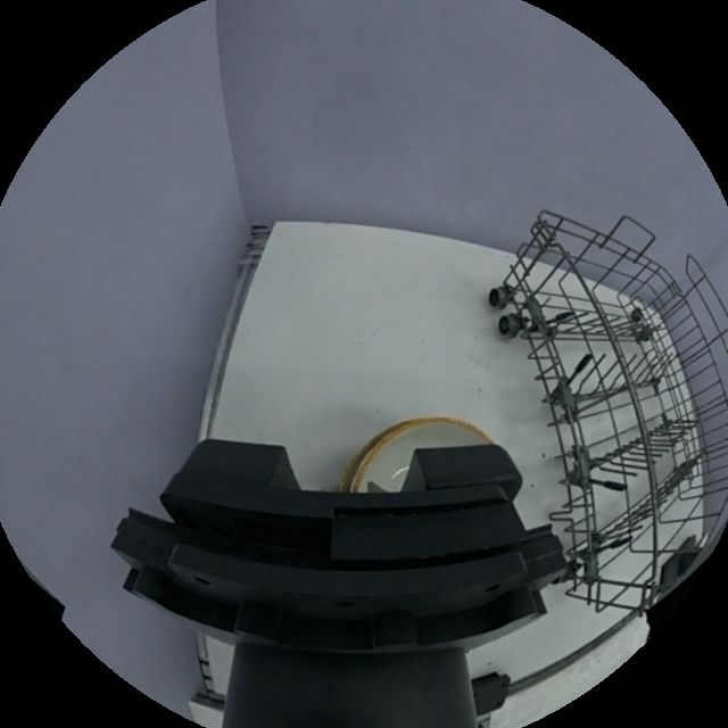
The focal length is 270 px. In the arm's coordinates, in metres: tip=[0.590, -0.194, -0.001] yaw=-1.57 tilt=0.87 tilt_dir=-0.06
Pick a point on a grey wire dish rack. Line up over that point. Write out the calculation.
Grey wire dish rack: pixel (513, 328)
Where the gripper would land: (352, 486)
Gap right in the image ≈ 0.213 m
Gap up in the image ≈ 0.182 m
Image right, in the arm's axes = (cos(yaw), sin(yaw)) = (cos(-1.57), sin(-1.57)) = (0.001, -1.000)
Image up, in the arm's axes = (-sin(yaw), cos(yaw)) = (1.000, 0.001)
Move = gap right × image right + gap up × image up = 0.213 × (0.001, -1.000) + 0.182 × (1.000, 0.001) = (0.182, -0.213) m
Goal = tip + move = (0.590, -0.194) + (0.182, -0.213) = (0.772, -0.407) m
Length of the move = √(0.182² + (-0.213)²) = 0.280 m
Already lined up (within 0.02 m)? 0.280 ≥ 0.02, so no
